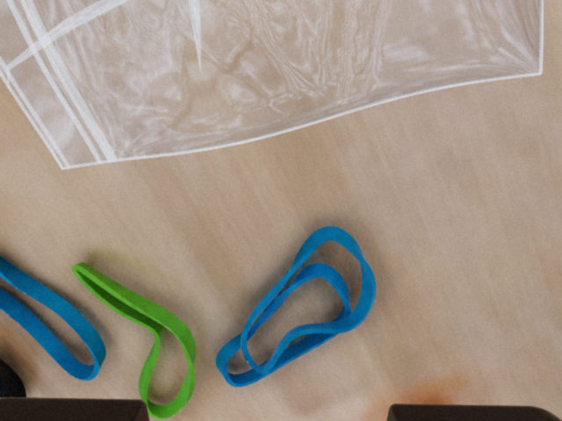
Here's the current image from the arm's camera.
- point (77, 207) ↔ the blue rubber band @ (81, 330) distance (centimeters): 4.6
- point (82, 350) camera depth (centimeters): 16.5
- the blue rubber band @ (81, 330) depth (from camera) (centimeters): 15.4
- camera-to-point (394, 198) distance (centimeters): 14.5
